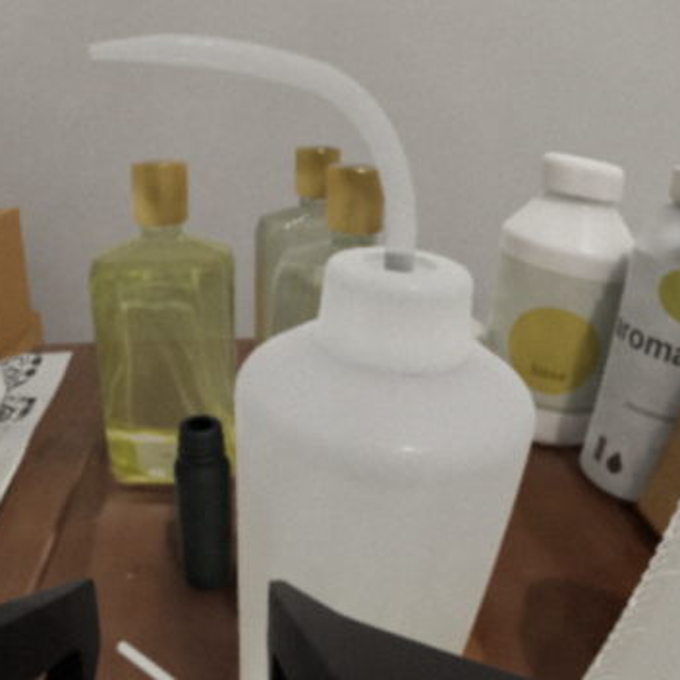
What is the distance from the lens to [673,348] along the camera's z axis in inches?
12.30

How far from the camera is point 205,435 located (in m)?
0.233

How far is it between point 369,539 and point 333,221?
0.186 meters

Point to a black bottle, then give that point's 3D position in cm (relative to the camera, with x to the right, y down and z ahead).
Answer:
(211, 497), at (-5.0, 6.2, 24.1)

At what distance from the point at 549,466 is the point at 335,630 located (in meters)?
0.349

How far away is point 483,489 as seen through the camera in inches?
5.08

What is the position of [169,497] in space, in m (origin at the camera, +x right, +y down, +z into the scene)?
(-0.091, 0.084, 0.323)

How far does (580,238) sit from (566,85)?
76.2 centimetres

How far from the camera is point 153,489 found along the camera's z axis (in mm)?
328

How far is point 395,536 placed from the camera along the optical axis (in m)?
0.127

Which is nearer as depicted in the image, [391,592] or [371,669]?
[371,669]

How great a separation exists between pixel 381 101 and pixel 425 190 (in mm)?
160

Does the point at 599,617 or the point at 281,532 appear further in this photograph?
the point at 599,617

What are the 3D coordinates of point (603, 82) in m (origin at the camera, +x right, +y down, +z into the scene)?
(0.463, -0.454, 0.984)

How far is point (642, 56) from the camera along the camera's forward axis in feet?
3.195

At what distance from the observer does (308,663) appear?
0.059m

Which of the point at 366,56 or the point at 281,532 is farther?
the point at 366,56

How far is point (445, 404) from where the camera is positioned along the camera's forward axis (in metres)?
0.129
